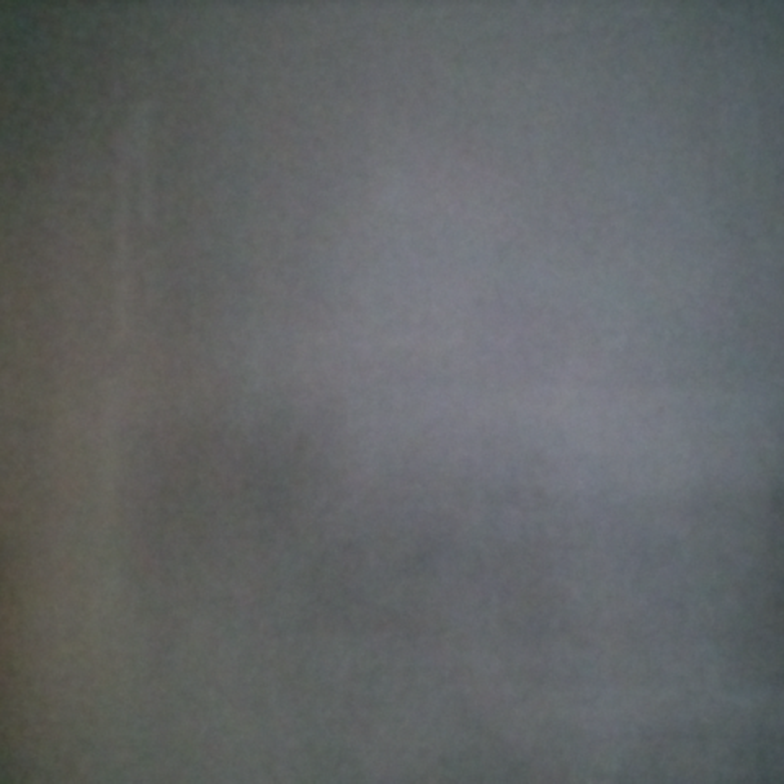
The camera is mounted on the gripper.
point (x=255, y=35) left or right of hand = left
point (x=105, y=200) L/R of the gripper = left
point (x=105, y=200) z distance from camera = 11.4cm
